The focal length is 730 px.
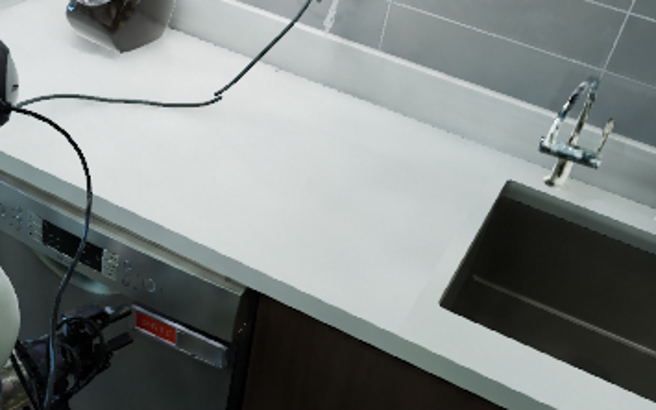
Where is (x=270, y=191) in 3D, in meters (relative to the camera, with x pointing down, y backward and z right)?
(-0.022, -1.171, -0.093)

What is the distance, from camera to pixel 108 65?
4.675 feet

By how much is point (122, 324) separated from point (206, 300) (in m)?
0.205

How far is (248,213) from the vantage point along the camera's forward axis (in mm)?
1113

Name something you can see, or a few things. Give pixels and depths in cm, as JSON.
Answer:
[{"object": "dirty clean magnet sign", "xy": [139, 318], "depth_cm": 114.9}, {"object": "glass jar", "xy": [137, 24], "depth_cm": 146.0}]

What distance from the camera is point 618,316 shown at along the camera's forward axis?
4.504 feet

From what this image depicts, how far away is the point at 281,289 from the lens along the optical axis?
1.006m

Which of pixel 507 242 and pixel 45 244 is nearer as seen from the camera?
pixel 45 244

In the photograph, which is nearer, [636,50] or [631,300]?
[636,50]

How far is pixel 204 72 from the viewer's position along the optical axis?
147.0 cm

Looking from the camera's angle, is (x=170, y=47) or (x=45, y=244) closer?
(x=45, y=244)

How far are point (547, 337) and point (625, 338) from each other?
15.5cm

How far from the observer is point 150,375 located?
4.004ft

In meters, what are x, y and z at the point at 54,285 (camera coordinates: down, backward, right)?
(0.136, -1.207, -0.461)

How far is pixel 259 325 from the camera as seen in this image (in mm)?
1078

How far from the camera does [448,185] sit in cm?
128.0

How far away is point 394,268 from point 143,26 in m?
0.774

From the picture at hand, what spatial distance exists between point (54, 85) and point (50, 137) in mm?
181
